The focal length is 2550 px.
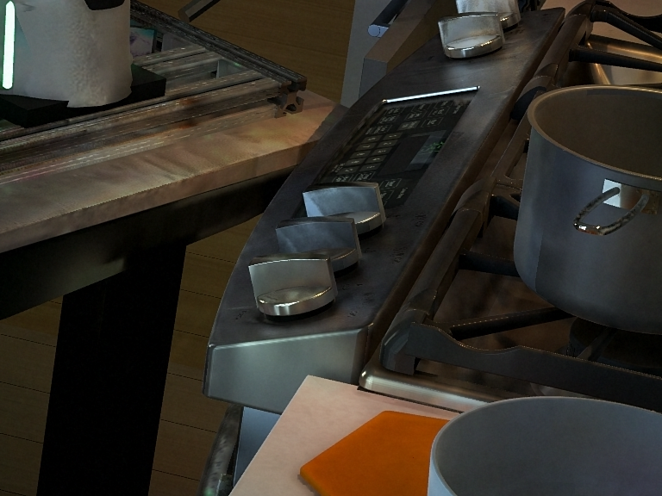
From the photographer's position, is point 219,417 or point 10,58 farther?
point 219,417

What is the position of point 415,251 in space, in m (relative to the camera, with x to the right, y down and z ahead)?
(0.055, 0.003, 1.679)

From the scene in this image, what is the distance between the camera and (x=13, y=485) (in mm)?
3246

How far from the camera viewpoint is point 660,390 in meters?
1.522

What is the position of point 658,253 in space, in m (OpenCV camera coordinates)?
(0.201, 0.003, 1.560)

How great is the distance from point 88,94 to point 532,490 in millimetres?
1014

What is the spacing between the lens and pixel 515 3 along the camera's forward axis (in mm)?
2203

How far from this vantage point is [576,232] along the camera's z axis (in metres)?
1.575

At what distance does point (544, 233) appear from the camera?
62.83 inches

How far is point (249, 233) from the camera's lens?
4109mm

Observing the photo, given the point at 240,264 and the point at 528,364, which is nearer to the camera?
the point at 528,364

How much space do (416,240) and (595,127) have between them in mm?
140

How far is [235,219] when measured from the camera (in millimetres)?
2356

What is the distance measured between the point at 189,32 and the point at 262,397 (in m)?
0.992

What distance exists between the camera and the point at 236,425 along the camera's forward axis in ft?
5.902

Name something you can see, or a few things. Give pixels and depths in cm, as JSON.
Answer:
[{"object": "range knob", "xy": [469, 26], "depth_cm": 214.3}]

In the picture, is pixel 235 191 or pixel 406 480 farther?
pixel 235 191

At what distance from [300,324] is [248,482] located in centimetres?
18.3
